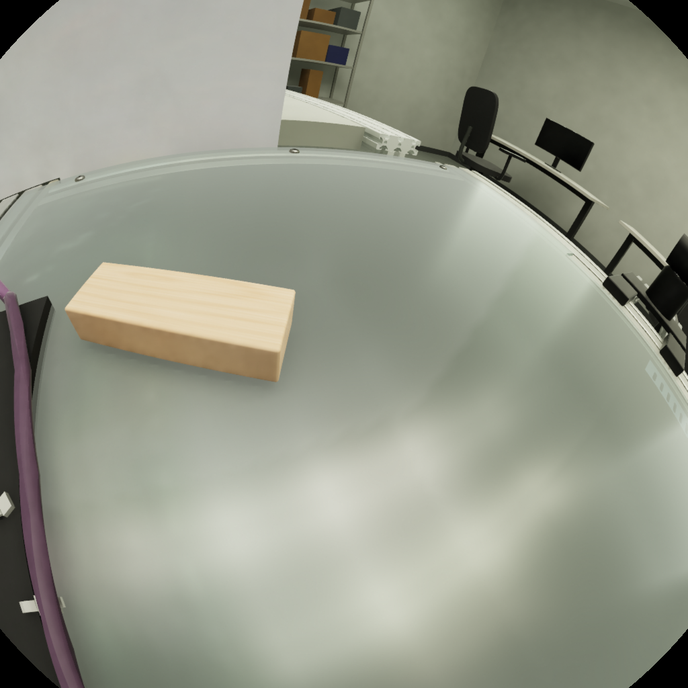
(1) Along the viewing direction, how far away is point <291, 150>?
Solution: Estimated at 23.3 centimeters.
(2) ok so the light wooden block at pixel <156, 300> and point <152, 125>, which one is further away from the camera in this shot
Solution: I think point <152, 125>.
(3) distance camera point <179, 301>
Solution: Roughly 7.9 centimeters from the viewpoint.
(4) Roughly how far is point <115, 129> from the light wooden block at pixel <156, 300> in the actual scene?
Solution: ~24.1 centimeters
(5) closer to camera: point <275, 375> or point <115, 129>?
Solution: I'd say point <275, 375>.
